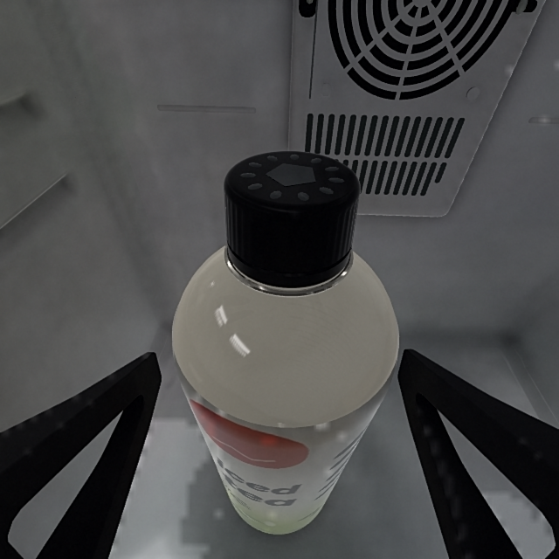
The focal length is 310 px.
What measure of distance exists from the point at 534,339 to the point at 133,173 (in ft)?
1.183

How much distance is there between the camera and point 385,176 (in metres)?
0.189

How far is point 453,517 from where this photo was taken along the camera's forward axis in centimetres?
8.0

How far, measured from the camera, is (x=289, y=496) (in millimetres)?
118

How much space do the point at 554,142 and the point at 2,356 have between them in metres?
0.307

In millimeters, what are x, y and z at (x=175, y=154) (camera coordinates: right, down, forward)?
(-65, -79, 192)

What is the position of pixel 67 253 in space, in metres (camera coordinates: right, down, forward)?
(-0.117, -0.014, 0.169)

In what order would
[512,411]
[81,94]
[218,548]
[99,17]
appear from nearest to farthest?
[512,411]
[99,17]
[81,94]
[218,548]

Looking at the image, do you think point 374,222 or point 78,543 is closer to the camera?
point 78,543

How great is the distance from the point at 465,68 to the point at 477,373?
24.8 cm

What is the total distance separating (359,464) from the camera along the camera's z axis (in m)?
0.226

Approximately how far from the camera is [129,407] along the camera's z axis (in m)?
0.101

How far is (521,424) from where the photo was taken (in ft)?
0.205

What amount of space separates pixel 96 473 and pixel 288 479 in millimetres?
58

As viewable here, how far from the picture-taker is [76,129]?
0.172 metres

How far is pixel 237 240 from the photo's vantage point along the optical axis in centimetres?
6.6

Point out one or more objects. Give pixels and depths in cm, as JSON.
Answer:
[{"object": "clear plastic drink bottle", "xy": [281, 448], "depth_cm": 7.9}]

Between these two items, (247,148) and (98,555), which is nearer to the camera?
(98,555)
